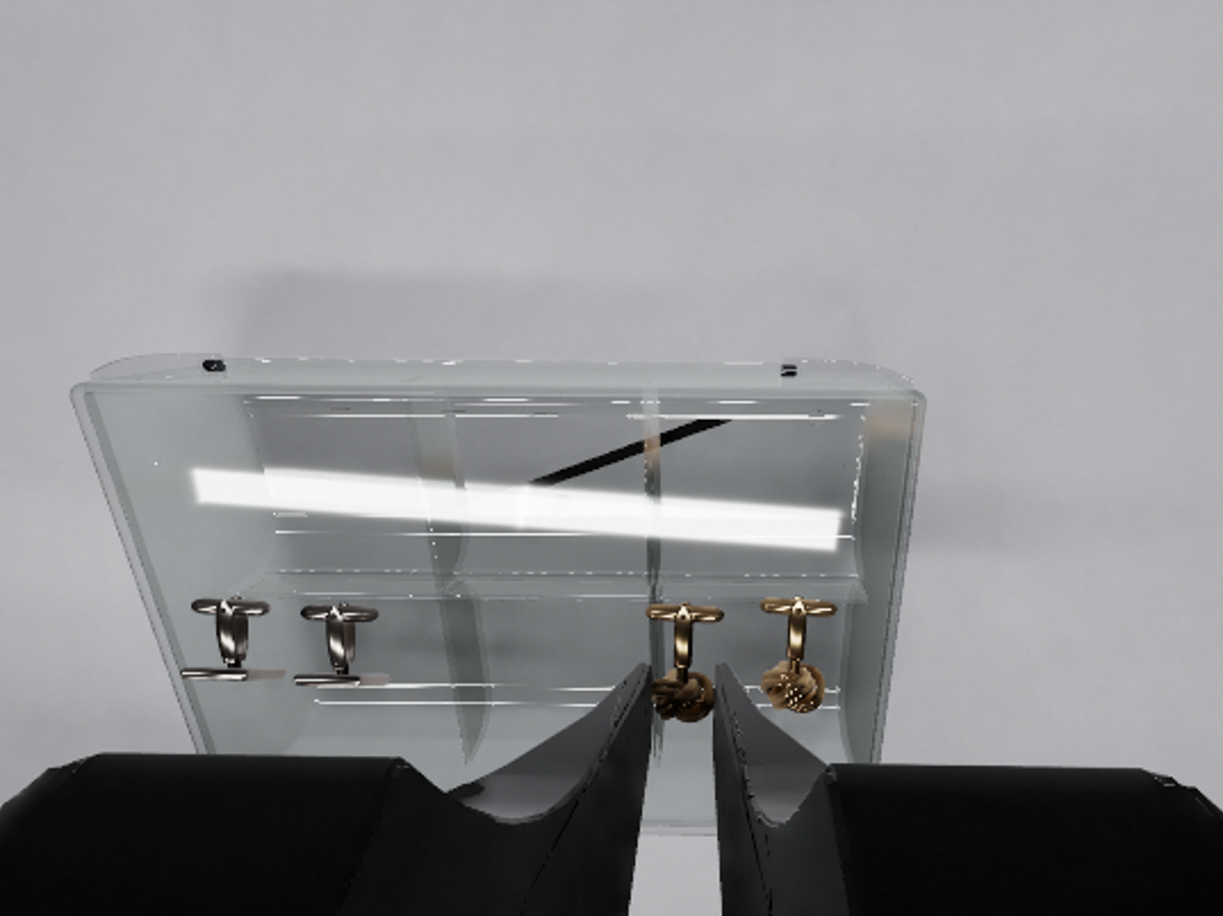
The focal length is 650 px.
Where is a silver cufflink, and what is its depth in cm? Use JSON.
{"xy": [342, 643], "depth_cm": 14.7}
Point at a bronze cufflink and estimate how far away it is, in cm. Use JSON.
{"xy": [668, 693], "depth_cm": 14.2}
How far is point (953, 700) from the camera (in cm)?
22.2
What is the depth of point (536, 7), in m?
0.151
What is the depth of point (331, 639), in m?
0.147
